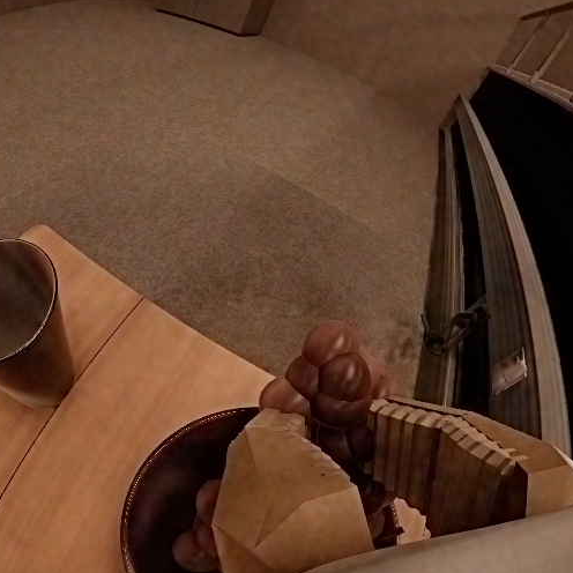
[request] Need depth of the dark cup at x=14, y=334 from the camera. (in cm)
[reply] 18.4 cm
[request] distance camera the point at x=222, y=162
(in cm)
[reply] 119.9 cm
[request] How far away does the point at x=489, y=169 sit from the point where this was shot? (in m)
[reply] 1.050 m
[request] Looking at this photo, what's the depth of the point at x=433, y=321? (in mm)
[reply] 1053 mm
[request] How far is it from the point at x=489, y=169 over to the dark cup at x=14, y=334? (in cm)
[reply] 137.0 cm
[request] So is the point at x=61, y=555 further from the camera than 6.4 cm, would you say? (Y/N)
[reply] Y
